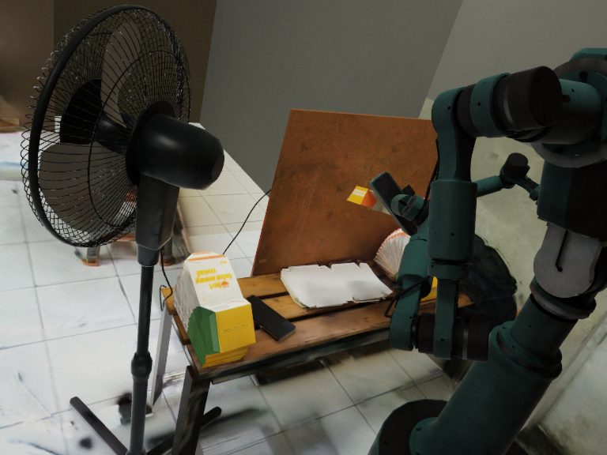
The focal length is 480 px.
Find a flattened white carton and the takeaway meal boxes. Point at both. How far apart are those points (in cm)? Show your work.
Flattened white carton: at (338, 292), depth: about 145.0 cm
Takeaway meal boxes: at (230, 316), depth: about 103.9 cm
Difference in the image plane: about 26.6 cm
Depth difference = 145.0 - 103.9 = 41.1 cm
Total distance = sqrt(difference in the image plane^2 + depth difference^2) = sqrt(26.6^2 + 41.1^2) = 49.0 cm
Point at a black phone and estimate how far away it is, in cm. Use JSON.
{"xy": [262, 314], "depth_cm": 128.7}
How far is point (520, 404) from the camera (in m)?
1.037
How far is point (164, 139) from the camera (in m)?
0.772
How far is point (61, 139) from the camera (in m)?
0.781
